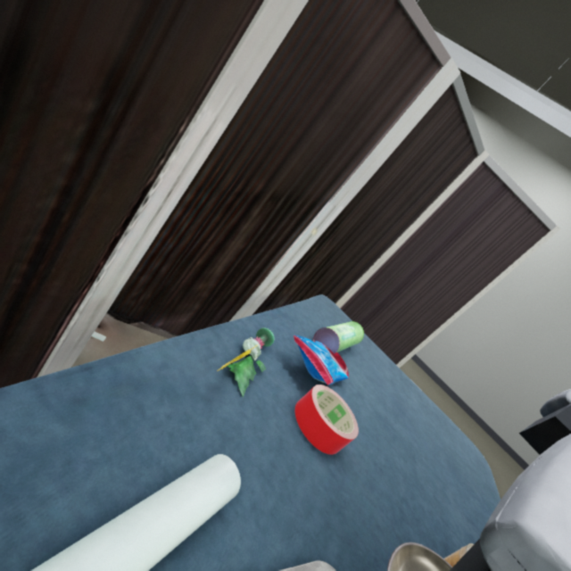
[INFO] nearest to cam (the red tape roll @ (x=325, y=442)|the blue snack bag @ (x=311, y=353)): red tape roll
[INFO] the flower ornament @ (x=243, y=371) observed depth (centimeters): 50.4
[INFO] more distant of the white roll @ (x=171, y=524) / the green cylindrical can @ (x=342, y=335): green cylindrical can
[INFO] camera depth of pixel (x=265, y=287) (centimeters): 124.0
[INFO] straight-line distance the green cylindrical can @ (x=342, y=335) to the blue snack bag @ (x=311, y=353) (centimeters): 18.7
